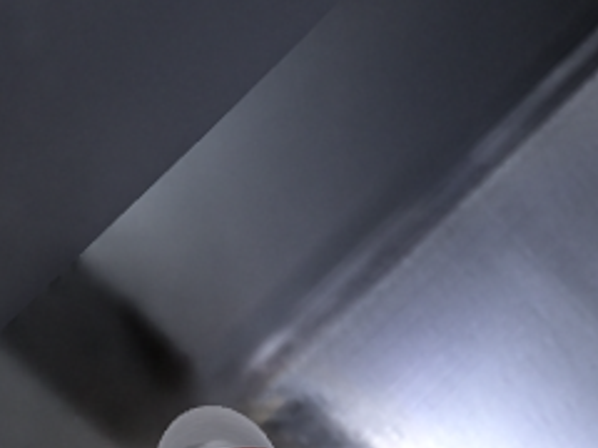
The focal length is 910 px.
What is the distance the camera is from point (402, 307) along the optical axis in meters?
0.27

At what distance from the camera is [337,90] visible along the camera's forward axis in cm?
26.8

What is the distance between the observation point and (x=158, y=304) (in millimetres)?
256

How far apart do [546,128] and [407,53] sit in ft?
0.15

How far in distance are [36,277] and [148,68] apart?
0.276 ft

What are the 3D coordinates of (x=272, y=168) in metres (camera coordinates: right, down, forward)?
(-0.008, -0.016, 0.264)

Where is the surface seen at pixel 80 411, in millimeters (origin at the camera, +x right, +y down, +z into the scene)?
(-62, 54, 251)

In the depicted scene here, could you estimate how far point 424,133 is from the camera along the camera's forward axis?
27.1 cm

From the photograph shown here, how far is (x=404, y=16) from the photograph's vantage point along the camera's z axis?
0.27 metres

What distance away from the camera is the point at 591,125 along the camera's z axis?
0.28 metres

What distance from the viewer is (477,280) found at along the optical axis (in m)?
0.27

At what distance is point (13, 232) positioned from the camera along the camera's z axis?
0.598ft

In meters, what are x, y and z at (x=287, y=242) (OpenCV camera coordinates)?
(-0.003, 0.006, 0.263)

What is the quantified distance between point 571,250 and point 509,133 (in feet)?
0.12

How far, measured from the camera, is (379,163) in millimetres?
268
